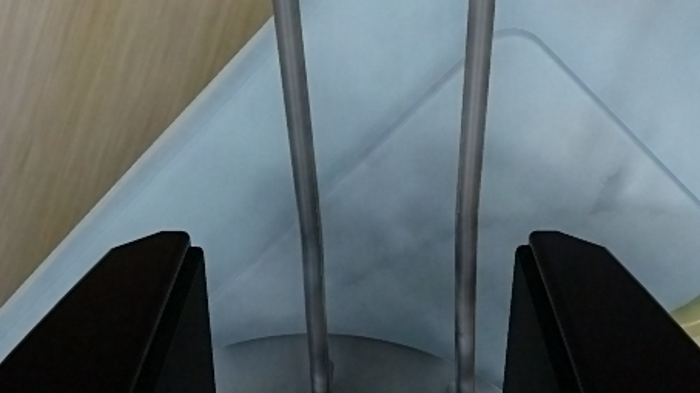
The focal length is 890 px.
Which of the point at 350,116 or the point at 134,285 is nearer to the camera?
the point at 134,285

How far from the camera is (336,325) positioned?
14.2cm

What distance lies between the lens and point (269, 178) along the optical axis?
0.13 metres

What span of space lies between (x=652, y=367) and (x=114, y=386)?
4.1 centimetres

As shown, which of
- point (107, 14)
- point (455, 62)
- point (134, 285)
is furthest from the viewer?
point (107, 14)

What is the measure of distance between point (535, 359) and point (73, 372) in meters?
0.04

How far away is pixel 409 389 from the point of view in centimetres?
12.7

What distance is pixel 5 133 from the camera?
0.22 m

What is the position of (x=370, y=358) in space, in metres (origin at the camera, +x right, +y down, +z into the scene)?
(0.003, 0.024, 0.132)

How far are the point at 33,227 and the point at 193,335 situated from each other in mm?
165

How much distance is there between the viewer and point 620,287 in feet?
0.27

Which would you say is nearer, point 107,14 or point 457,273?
point 457,273

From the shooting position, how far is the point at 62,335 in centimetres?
7.4

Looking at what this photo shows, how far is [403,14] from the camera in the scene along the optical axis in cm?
12.2

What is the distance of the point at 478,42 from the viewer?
8.2 centimetres

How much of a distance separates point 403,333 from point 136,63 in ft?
0.36

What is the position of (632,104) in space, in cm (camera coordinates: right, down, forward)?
(4.0, -1.3, 12.6)

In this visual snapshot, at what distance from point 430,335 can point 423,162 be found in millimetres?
30

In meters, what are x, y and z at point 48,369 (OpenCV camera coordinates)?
(-0.023, 0.013, 0.070)

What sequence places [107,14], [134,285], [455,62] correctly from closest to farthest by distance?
[134,285]
[455,62]
[107,14]

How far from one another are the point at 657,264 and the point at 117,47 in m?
0.14

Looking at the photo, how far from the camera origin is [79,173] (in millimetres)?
229
